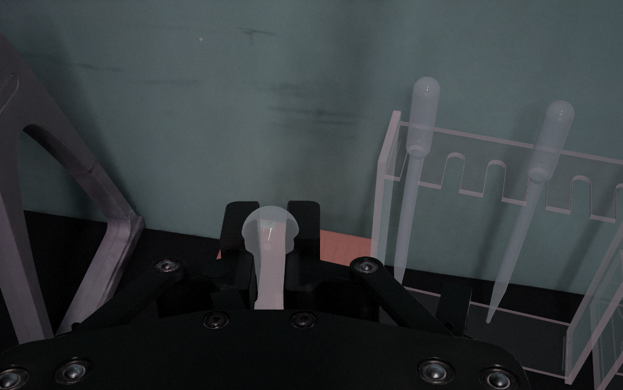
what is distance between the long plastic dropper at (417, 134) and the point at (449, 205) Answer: 13.4 cm.
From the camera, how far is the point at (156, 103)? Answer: 47.7 cm.
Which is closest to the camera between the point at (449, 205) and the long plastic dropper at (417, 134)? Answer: The long plastic dropper at (417, 134).
